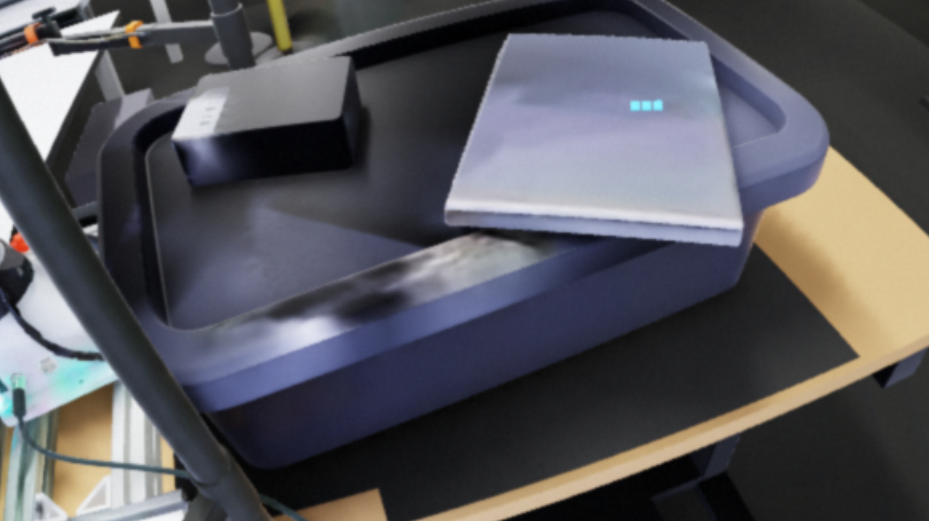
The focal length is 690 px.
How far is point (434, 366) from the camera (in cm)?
58.7
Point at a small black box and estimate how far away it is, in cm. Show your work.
Position in the image: (255, 105)
Edge pixels: (173, 134), (359, 111)
Apparent span = √((359 − 173)² + (134 − 111)²) = 187 px
Real span ≈ 16.8 cm
Depth = focal length × real span / apparent span = 690 × 16.8 / 187 = 62.0 cm
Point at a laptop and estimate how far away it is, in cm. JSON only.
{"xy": [576, 138], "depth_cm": 51.9}
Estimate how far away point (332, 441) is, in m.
0.619
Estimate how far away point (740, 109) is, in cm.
59.4
